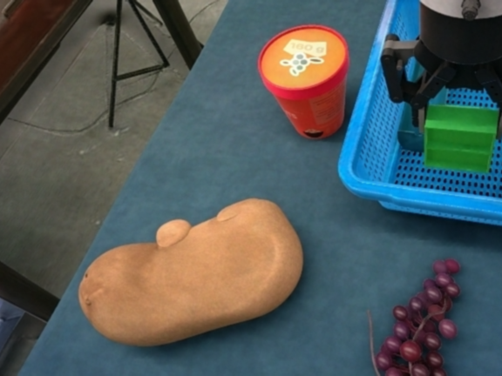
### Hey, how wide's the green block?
0.062 m

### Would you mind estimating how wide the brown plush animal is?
0.134 m

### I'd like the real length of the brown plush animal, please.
0.240 m

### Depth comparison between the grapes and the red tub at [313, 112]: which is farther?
the red tub

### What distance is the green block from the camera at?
0.485 m

